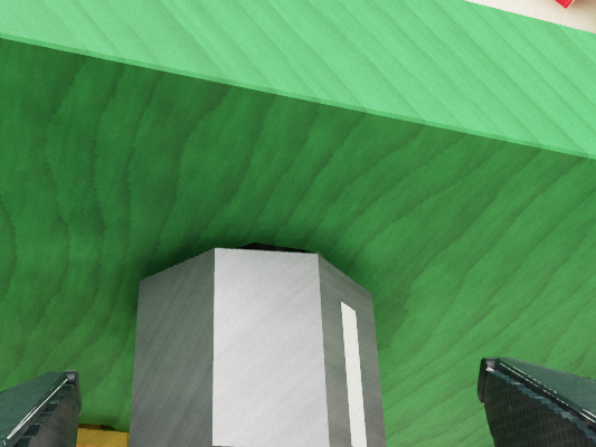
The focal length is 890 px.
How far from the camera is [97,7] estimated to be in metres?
0.080

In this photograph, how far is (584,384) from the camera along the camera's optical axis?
3.62 inches

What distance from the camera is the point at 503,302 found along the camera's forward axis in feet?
0.392

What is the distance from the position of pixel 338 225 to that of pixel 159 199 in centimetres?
2.1

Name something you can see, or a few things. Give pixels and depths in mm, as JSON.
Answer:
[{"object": "grey octagonal cylinder", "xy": [289, 330], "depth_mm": 94}]

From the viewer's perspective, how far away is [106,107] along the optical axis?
3.22 inches

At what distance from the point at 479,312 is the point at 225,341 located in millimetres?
43

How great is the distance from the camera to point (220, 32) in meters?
0.084

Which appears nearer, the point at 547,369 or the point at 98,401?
the point at 547,369

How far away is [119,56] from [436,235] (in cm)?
4.5

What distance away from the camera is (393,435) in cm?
15.8

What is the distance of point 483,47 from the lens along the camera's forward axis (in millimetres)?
98

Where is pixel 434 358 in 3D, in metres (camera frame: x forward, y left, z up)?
(0.132, -0.020, -0.020)

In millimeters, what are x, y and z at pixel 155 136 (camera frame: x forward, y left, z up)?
(86, 14, 8)

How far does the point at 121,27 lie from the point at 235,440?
41 millimetres

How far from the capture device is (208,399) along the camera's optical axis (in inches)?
3.50
